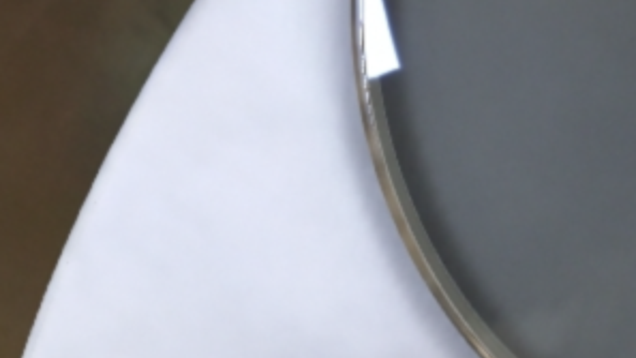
camera distance: the spot at (382, 185) less than the spot at (16, 176)?
=> yes
Which of the spot at (288, 125) and the spot at (41, 176) is the camera farther from?
=> I think the spot at (41, 176).
For this image, determine the depth of the spot at (258, 7).
=> The depth is 259 mm.
I'd like to know the distance between the spot at (288, 125) and the spot at (422, 281).
=> Somewhere around 50 mm.
How far is the spot at (279, 241) from me, looking through this camera?
=> I'd say 268 mm.
How far is the spot at (422, 281) from me, looking through this camera?
=> Maybe 267 mm.
The spot at (279, 241) and the spot at (16, 176): distance?
=> The distance is about 800 mm.
